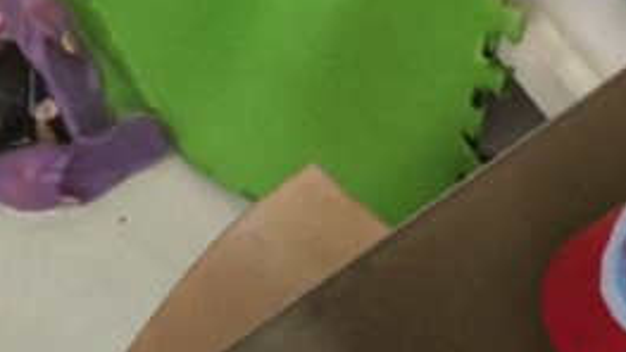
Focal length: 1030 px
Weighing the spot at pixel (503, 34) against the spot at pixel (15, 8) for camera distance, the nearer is the spot at pixel (503, 34).
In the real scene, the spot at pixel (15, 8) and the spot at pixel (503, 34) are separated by 64.6 cm, point to point.
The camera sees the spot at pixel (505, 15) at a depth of 73.4 cm.
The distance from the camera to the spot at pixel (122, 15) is 117.4 cm.
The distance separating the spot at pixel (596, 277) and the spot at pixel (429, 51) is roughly 59.6 cm.
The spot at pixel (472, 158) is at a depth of 87.3 cm.
